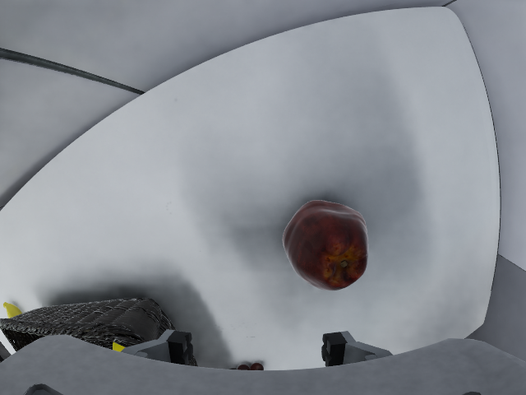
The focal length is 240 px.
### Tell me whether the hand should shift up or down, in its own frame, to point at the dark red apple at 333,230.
up

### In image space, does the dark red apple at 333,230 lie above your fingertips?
yes

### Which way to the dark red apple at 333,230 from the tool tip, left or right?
right

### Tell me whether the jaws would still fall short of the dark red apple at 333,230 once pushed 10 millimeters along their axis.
yes

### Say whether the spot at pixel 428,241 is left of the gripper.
no

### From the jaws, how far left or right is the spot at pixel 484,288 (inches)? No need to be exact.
right 16 inches

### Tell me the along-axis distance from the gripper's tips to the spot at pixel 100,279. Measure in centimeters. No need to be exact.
roughly 12 centimeters

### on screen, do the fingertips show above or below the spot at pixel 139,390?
above

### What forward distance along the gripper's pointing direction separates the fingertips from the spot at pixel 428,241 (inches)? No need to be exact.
roughly 5 inches

